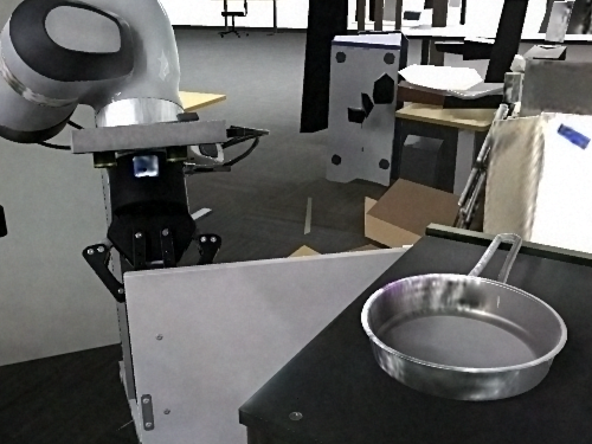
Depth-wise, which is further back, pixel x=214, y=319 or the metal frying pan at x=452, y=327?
Pixel x=214, y=319 sits farther back.
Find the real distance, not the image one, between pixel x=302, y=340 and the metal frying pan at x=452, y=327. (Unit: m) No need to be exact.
Close to 0.19 m.
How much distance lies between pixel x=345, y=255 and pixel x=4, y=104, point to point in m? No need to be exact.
0.36 m
